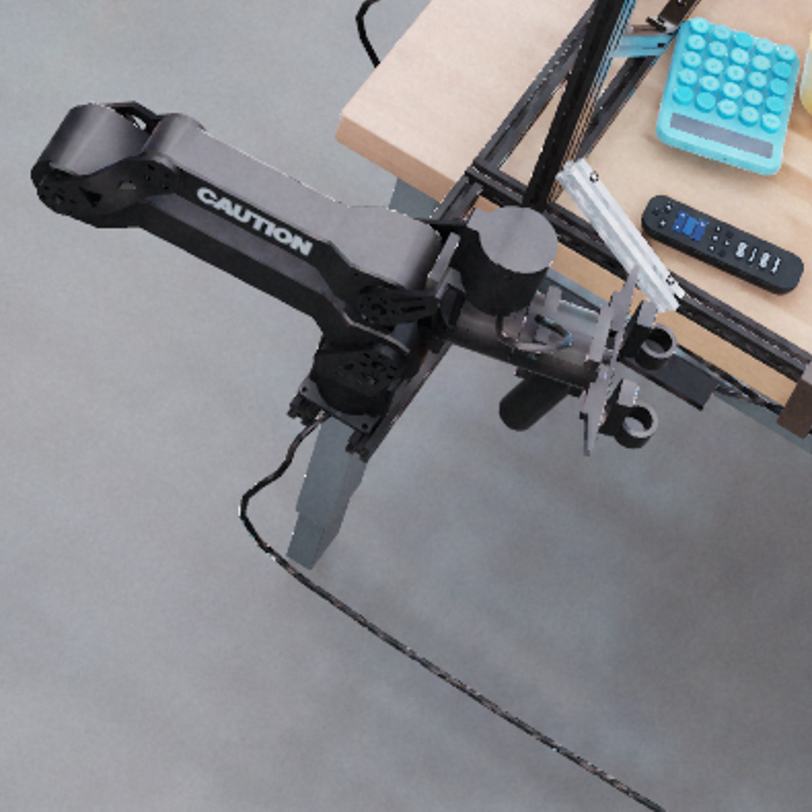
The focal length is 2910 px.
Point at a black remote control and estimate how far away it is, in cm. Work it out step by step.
Location: (704, 243)
Endpoints: (643, 210), (799, 280)
Size in the image = √((799 - 643)² + (280 - 210)²) = 171 px
Actual size ≈ 14.3 cm
Depth = focal length × actual size / size in the image = 2910 × 14.3 / 171 = 243.4 cm
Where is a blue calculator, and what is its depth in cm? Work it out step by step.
Location: (730, 89)
Endpoints: (666, 80), (788, 110)
Size in the image = √((788 - 666)² + (110 - 80)²) = 126 px
Actual size ≈ 11.1 cm
Depth = focal length × actual size / size in the image = 2910 × 11.1 / 126 = 256.4 cm
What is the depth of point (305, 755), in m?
3.022
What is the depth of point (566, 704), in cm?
312.5
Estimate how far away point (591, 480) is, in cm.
328.8
